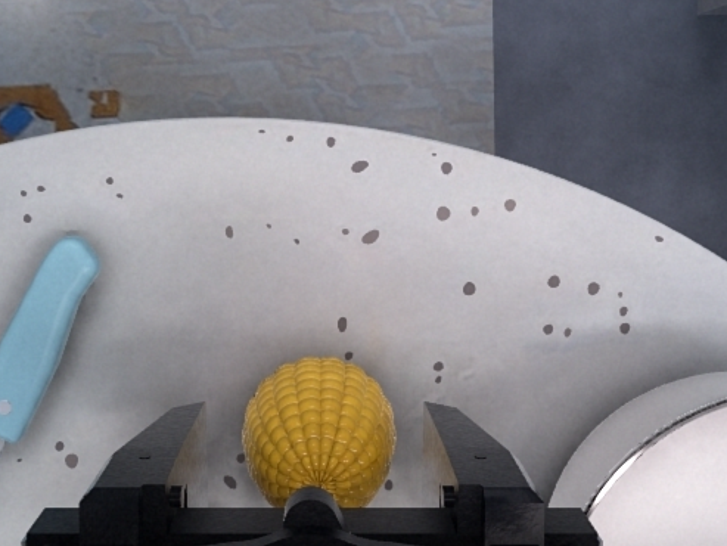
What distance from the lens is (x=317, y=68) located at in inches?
27.25

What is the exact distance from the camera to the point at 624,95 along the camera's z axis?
71.0cm

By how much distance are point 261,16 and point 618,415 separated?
21.97 inches

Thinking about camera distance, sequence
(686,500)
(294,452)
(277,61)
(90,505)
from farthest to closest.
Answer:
(277,61)
(686,500)
(294,452)
(90,505)

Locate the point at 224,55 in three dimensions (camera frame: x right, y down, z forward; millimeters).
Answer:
(-115, -180, 686)

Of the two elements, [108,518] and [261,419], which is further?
[261,419]

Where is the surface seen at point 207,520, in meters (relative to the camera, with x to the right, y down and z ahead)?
(-0.028, 0.045, 0.150)

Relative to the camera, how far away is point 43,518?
0.489ft

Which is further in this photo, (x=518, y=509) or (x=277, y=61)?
(x=277, y=61)

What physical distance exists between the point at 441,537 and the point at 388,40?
59.4 centimetres

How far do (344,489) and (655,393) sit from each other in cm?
8.0

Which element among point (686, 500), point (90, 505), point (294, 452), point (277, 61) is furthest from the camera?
point (277, 61)

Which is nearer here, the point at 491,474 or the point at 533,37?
the point at 491,474

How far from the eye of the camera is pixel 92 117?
688 millimetres

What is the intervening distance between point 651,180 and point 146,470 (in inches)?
25.59

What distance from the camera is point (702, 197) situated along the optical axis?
72.7 cm

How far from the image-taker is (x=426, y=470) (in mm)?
188

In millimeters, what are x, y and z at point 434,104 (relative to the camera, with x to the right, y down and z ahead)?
(59, -141, 702)

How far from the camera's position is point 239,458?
21.0 cm

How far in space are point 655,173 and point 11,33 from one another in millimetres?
552

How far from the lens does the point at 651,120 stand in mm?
714

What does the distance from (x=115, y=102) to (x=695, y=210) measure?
0.500m

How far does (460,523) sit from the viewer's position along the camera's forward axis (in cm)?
14.6
